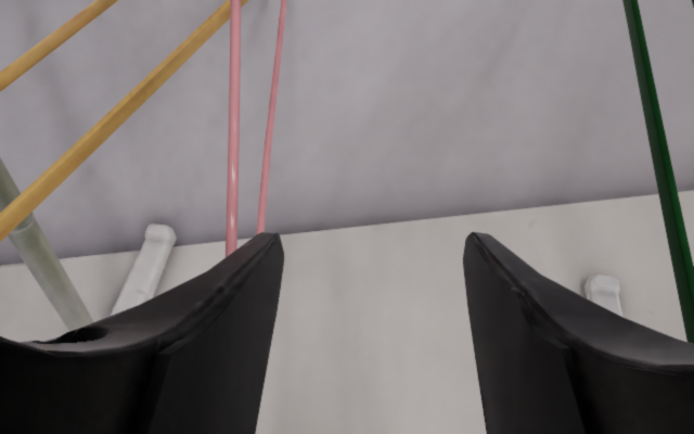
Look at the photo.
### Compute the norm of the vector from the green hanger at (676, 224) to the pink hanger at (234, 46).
About 233mm

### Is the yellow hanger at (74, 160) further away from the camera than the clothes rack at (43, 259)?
No

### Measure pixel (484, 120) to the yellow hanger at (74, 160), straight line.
About 449mm

